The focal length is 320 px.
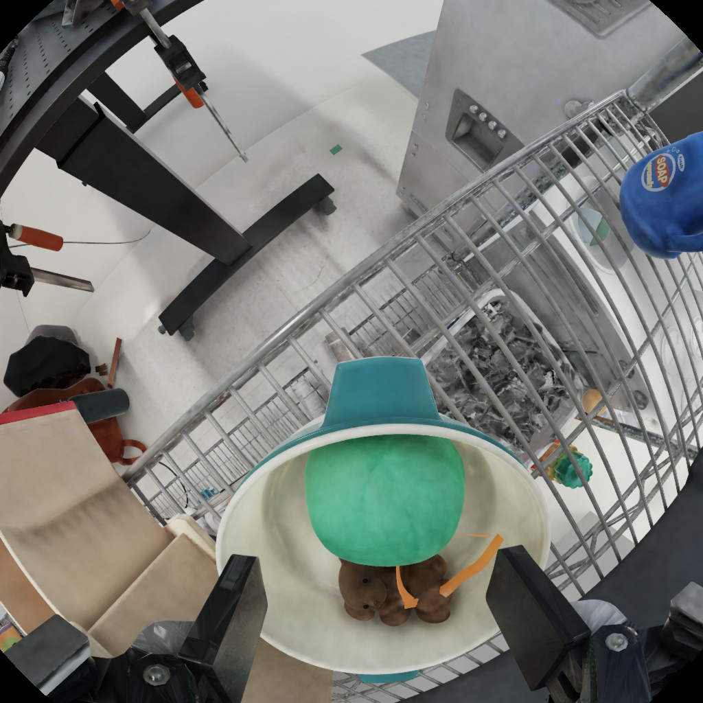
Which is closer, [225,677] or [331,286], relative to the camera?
[225,677]

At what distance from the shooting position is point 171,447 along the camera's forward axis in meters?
0.17

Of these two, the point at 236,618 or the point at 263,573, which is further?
the point at 263,573

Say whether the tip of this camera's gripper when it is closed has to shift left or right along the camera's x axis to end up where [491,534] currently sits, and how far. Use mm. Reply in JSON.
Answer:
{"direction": "right", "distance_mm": 63}

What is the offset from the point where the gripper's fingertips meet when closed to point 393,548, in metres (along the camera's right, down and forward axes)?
(0.006, 0.000, 0.012)

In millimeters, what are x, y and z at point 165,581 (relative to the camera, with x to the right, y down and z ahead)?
(-89, 110, 105)

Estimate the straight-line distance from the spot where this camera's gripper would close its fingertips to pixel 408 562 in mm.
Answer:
25

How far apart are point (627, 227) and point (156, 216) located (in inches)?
23.23

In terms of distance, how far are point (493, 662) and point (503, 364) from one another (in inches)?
22.43

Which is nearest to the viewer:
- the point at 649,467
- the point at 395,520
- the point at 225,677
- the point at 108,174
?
the point at 225,677

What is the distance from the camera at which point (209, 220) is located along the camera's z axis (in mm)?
545

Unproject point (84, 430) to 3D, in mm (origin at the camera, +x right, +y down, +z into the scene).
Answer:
(-159, 47, 138)

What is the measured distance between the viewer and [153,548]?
125 millimetres

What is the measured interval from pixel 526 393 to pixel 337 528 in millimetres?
633

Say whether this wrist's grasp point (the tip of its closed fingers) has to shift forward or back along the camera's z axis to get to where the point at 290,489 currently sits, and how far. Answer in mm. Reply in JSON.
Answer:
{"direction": "forward", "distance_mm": 71}

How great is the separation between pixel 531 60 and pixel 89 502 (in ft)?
1.72

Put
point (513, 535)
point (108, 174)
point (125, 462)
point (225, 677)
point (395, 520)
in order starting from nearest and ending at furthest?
point (225, 677) → point (395, 520) → point (513, 535) → point (108, 174) → point (125, 462)

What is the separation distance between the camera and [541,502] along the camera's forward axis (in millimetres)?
86

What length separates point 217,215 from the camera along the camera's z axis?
55.4 centimetres

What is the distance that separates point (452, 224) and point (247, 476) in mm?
145

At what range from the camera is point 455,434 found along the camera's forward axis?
0.09 metres

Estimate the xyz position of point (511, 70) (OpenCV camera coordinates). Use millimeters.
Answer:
(189, -331, 234)

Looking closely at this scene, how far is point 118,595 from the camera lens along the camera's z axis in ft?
0.28

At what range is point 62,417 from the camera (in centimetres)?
12.7

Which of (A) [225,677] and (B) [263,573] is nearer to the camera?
(A) [225,677]

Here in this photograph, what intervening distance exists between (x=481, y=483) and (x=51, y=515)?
0.21 meters

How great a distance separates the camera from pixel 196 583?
12.0 centimetres
